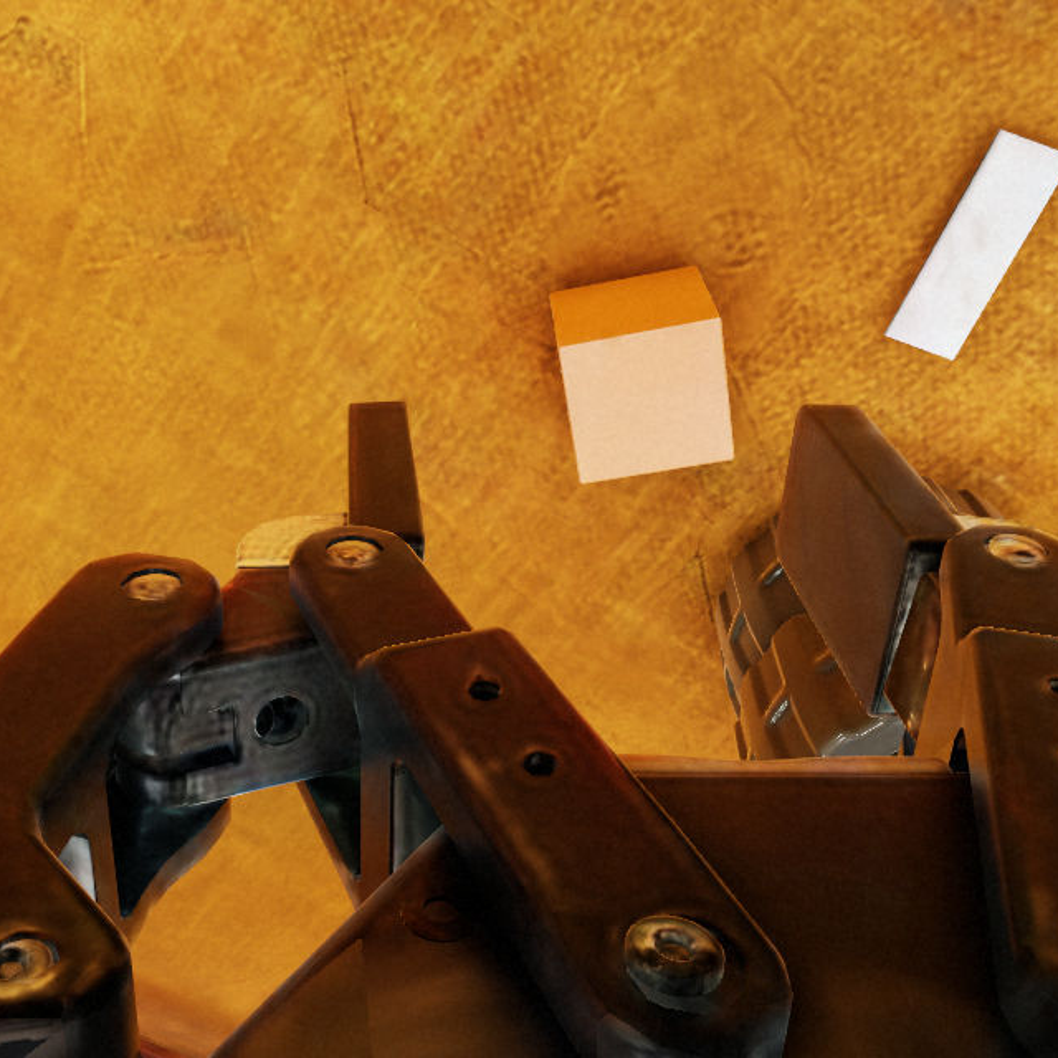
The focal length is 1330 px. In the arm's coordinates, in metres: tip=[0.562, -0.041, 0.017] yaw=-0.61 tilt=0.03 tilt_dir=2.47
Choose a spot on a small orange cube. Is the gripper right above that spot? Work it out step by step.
Small orange cube: at (657, 323)
Where the gripper would land: (533, 297)
Offset right in the picture ≈ 0.017 m
Offset up in the picture ≈ 0.004 m
Picture right, in the arm's axes = (cos(yaw), sin(yaw)) = (cos(-0.61), sin(-0.61)) = (0.820, -0.573)
Picture up, in the arm's axes = (-sin(yaw), cos(yaw)) = (0.573, 0.820)
Move = offset right × picture right + offset up × picture up = 0.017 × (0.820, -0.573) + 0.004 × (0.573, 0.820) = (0.016, -0.006) m
Goal = tip + move = (0.562, -0.041) + (0.016, -0.006) = (0.578, -0.047) m
Distance to move = √(0.016² + (-0.006)²) = 0.017 m
Lined up (within 0.02 m)? 0.017 < 0.02, so yes
